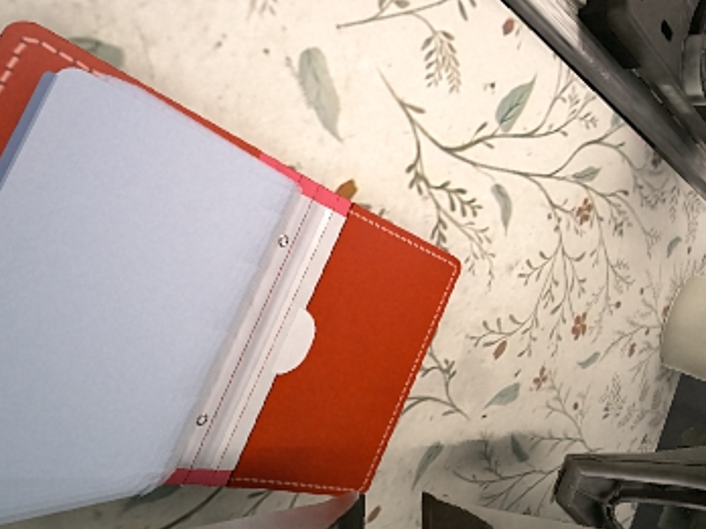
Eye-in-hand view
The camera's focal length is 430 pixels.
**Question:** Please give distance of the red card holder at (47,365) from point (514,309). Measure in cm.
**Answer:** 20.2 cm.

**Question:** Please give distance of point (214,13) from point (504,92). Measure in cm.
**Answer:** 12.6 cm.

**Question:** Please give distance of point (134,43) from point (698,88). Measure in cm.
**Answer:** 28.4 cm.

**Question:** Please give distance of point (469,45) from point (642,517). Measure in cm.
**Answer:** 57.9 cm.

